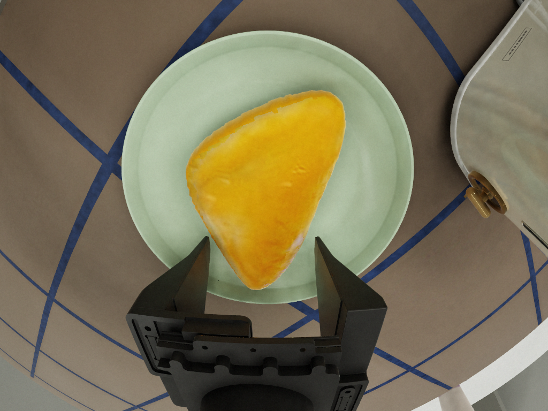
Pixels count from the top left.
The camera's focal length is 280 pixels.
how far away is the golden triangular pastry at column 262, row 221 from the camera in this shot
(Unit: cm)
16.8 centimetres
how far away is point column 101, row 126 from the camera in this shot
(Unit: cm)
17.6 centimetres
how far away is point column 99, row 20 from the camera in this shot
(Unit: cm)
13.9 centimetres
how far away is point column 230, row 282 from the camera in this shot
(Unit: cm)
21.9 centimetres
